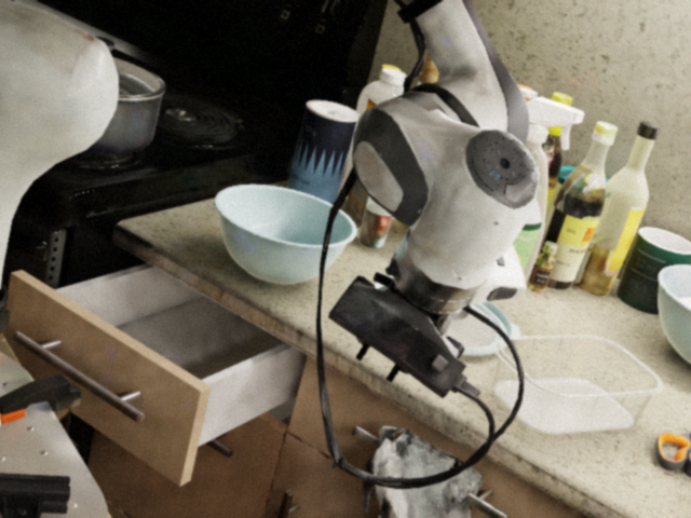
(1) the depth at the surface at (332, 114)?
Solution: Around 5.2 feet.
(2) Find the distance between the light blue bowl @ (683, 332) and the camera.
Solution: 4.5 feet from the camera.
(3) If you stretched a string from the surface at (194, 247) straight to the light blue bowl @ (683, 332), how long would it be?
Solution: Straight line: 2.1 feet.
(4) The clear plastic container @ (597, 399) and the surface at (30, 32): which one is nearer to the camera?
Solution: That would be the surface at (30, 32).
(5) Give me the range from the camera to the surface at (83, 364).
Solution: I'd estimate 4.0 feet.
